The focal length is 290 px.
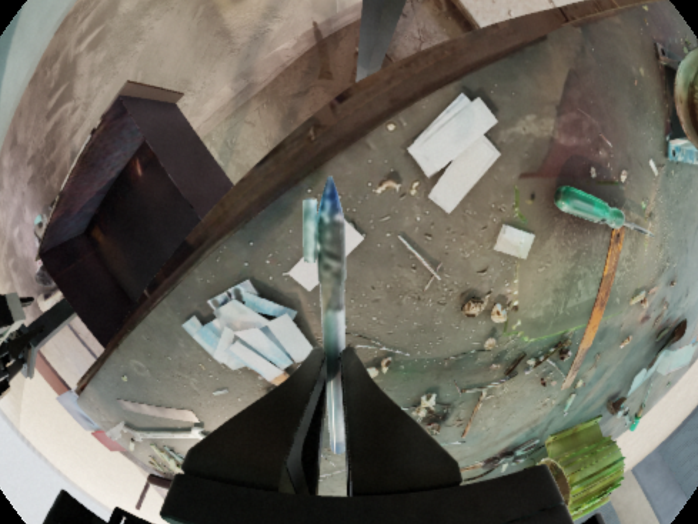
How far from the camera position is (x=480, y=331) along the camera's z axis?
0.222m

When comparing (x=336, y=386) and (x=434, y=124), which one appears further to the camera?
(x=434, y=124)

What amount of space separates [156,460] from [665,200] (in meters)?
0.842

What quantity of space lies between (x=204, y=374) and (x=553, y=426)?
46.3 cm

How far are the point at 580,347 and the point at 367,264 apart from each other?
0.260 meters

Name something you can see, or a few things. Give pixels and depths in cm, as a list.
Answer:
- pale blue pen (320, 237): 8.7 cm
- green screwdriver (575, 207): 16.0 cm
- loose paper strip (451, 136): 16.1 cm

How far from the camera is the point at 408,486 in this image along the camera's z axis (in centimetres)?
3.6

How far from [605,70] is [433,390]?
13.28 inches

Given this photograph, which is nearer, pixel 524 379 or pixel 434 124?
pixel 434 124

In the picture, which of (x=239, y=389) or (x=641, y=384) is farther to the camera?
(x=641, y=384)

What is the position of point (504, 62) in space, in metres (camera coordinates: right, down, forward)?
(0.107, -0.137, 0.142)

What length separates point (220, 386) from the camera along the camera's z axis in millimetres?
251

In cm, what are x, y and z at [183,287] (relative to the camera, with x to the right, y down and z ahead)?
(-13.6, 2.1, 20.8)

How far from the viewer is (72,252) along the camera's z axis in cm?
36.4

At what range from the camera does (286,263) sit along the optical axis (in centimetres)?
19.9

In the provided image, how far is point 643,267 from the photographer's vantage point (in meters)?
0.199

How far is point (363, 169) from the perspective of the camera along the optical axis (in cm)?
17.5

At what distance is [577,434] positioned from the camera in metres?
0.298
